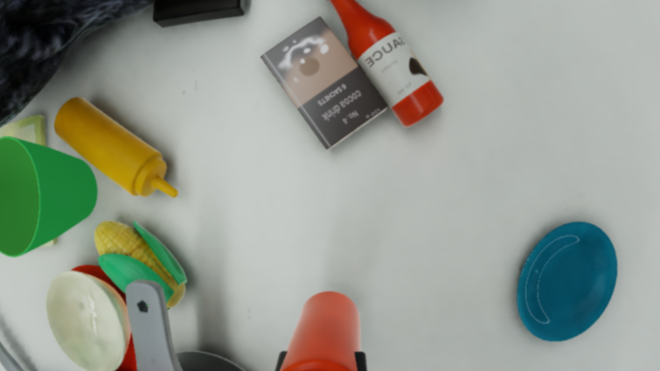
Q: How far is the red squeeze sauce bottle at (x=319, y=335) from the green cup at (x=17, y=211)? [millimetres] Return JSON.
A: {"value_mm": 245}
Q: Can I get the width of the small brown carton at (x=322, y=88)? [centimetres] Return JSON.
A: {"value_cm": 4.7}
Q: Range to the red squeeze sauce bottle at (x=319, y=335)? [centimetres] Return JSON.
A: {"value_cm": 14.6}
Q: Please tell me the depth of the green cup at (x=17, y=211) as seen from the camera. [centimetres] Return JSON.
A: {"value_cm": 20.1}
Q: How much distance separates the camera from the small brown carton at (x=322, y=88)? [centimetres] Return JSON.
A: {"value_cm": 22.6}
